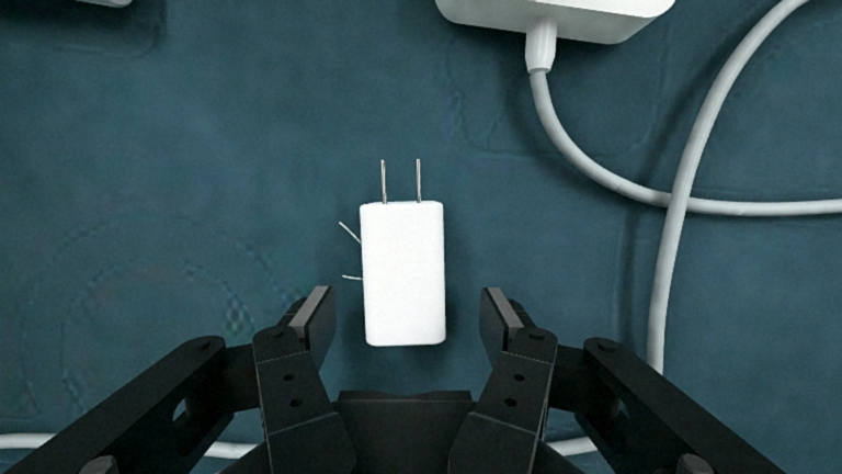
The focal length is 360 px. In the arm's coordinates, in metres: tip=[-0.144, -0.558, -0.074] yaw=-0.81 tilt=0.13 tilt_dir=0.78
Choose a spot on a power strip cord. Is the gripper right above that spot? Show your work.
Power strip cord: at (537, 83)
Going straight down, the gripper lands at: (408, 292)
Gap right in the picture ≈ 0.054 m
Gap up in the picture ≈ 0.095 m
Picture right, in the arm's axes = (cos(yaw), sin(yaw)) = (cos(-0.81), sin(-0.81)) = (0.689, -0.724)
Picture up, in the arm's axes = (-sin(yaw), cos(yaw)) = (0.724, 0.689)
Move = gap right × picture right + gap up × picture up = 0.054 × (0.689, -0.724) + 0.095 × (0.724, 0.689) = (0.106, 0.026) m
New position = tip + move = (-0.144, -0.558) + (0.106, 0.026) = (-0.038, -0.532) m
Distance to move = √(0.106² + 0.026²) = 0.109 m
Lined up (within 0.02 m)? 0.109 ≥ 0.02, so no
